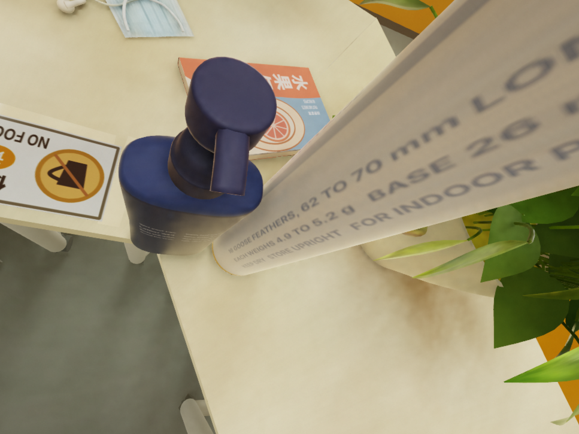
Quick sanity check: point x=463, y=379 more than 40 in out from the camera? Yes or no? no
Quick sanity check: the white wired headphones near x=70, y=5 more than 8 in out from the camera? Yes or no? yes
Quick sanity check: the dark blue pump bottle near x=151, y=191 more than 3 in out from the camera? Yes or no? yes
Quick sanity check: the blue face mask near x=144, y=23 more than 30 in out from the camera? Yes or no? no
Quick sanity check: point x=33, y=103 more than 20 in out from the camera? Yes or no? no
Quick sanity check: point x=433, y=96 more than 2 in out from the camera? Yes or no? yes
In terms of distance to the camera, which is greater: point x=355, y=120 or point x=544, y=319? Point x=544, y=319 is more distant.
